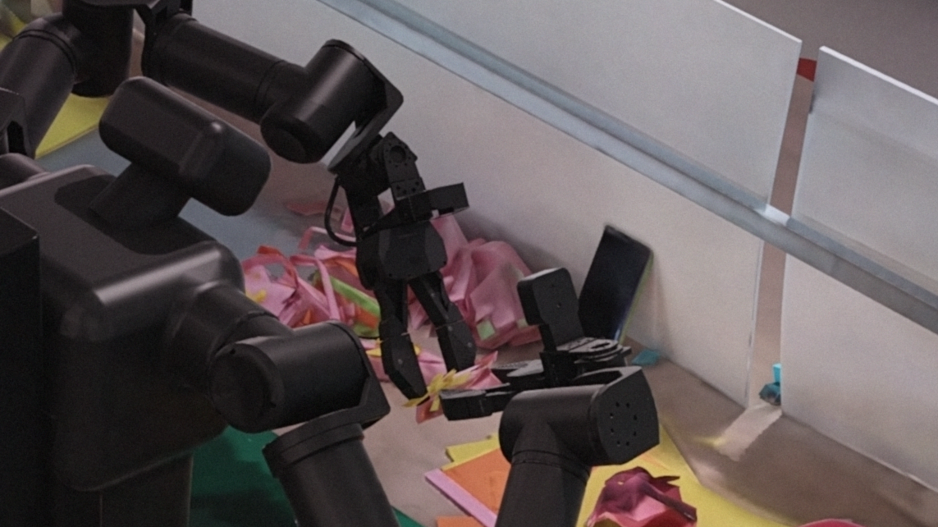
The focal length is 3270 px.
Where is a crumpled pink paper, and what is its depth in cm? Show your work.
Location: (677, 518)
Endpoints: (598, 495), (696, 513)
Span in the image = sqrt((696 - 598)**2 + (513 - 495)**2) = 100 px
Actual span ~ 10.7 cm
Distance = focal length * actual span / span in the image = 3270 * 10.7 / 100 = 349.9 cm
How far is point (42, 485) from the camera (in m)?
3.076
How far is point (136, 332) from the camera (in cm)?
299.4
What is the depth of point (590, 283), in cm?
382.4
